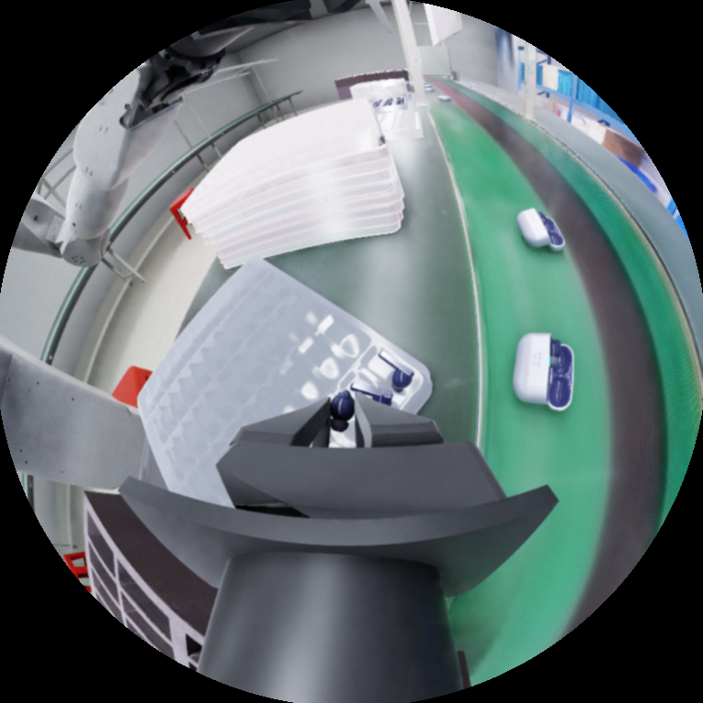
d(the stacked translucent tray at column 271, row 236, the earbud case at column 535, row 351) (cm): 30
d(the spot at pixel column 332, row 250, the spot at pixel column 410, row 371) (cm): 18
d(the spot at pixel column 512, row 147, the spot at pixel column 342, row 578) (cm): 70
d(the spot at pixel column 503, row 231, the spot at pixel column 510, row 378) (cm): 19
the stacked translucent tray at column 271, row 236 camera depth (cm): 27
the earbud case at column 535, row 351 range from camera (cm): 15
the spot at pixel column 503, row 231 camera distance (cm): 24
